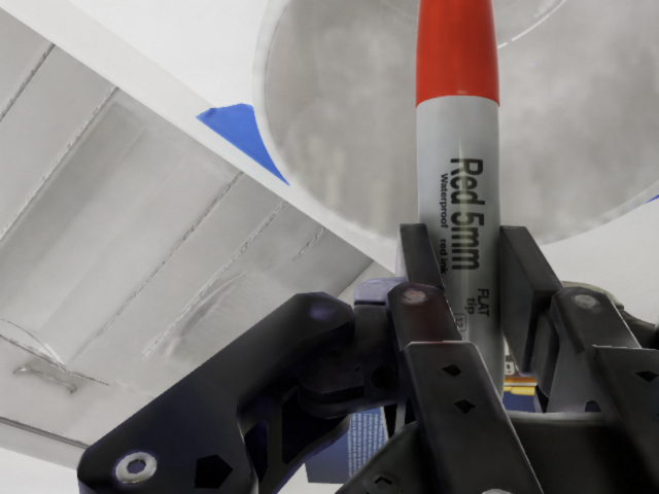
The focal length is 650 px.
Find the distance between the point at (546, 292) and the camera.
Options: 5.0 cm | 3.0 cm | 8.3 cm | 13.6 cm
13.6 cm
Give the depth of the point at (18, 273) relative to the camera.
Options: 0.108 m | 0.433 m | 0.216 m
0.433 m
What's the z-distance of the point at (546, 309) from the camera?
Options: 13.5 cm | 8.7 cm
13.5 cm
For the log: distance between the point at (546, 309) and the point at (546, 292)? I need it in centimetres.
0.3 cm
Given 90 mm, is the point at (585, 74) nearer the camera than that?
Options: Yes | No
No
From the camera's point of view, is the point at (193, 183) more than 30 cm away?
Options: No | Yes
Yes
